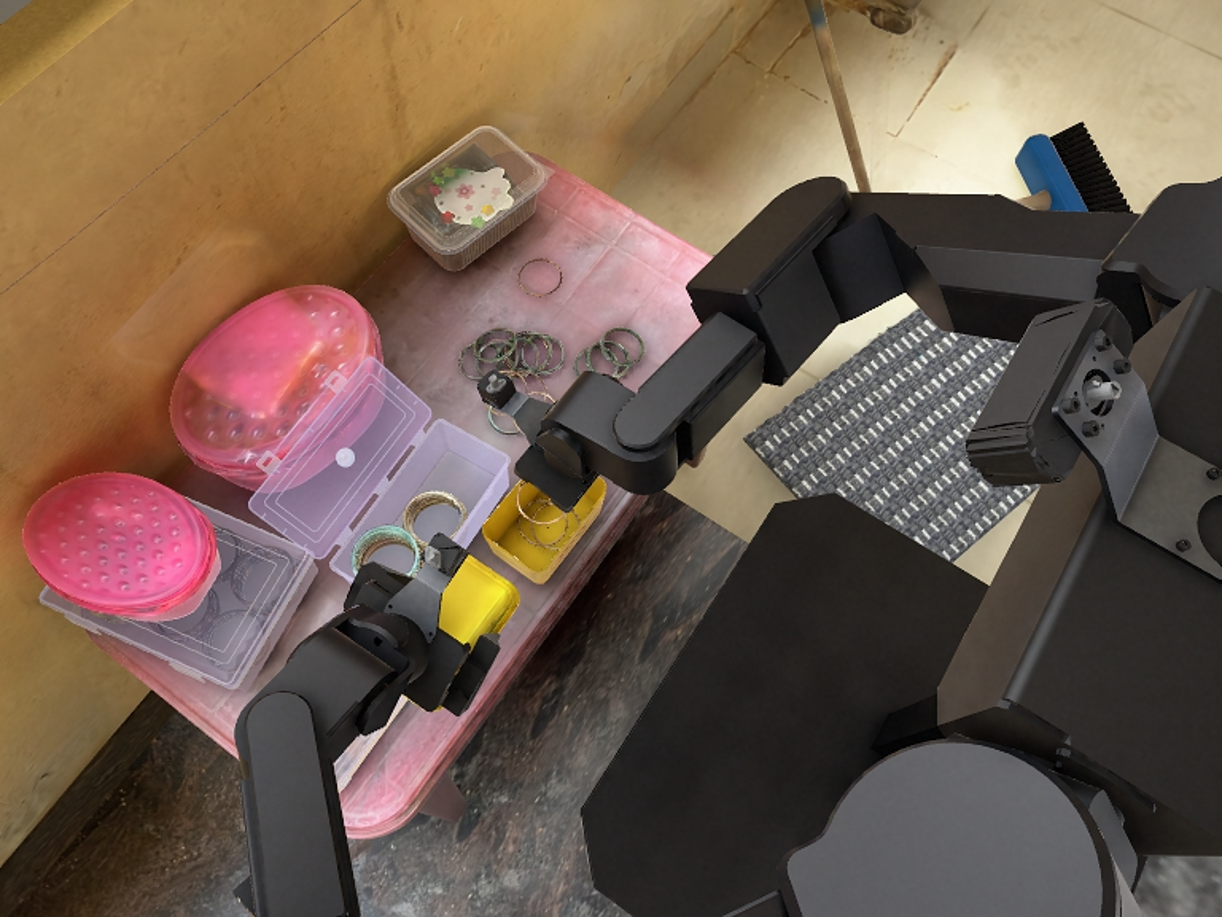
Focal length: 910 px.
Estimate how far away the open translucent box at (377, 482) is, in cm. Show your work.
Physical span ≈ 19.6 cm
Opposite edges: (323, 558), (431, 410)
Apparent span = sqrt((431 - 323)^2 + (558 - 410)^2) = 183 px
Depth = focal length * physical span / apparent span = 910 * 19.6 / 183 = 97.5 cm
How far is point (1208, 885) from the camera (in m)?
1.32
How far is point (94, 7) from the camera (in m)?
0.69
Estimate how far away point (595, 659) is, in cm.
141.2
